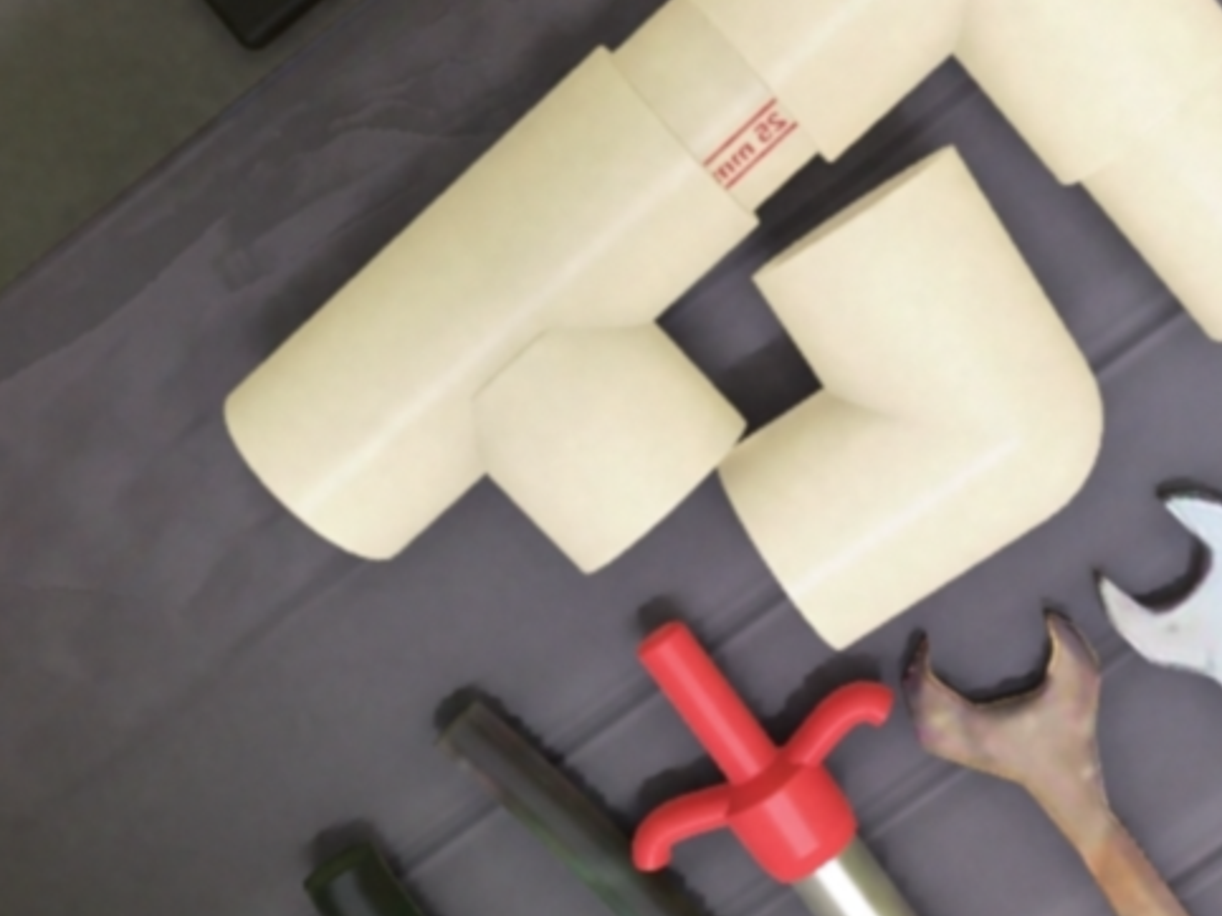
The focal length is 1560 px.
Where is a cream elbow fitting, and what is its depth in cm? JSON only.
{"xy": [1015, 413], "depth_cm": 24.0}
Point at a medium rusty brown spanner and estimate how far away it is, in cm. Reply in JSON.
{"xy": [987, 737], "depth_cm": 28.5}
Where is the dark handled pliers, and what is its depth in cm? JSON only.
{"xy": [545, 816], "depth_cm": 28.0}
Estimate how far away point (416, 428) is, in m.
0.239
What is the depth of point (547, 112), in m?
0.236
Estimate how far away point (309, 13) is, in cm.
47.9
